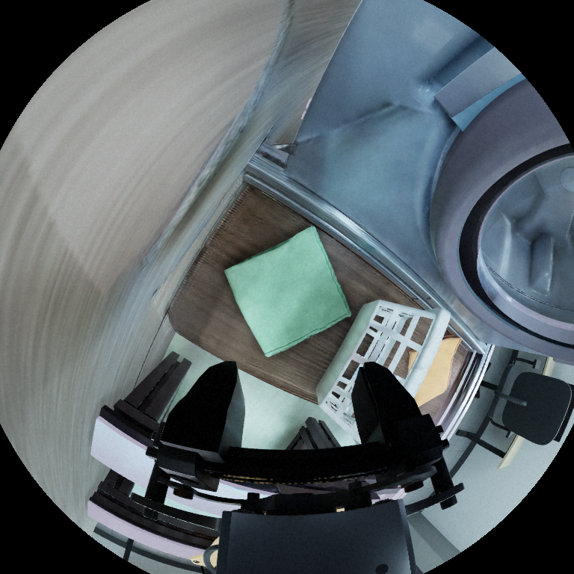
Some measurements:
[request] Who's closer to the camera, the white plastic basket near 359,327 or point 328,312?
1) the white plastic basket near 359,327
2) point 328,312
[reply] 1
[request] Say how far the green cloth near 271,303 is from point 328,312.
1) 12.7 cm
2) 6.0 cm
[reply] 2
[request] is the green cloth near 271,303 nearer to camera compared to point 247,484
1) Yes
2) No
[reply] 2
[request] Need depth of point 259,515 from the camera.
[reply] 1.8 cm
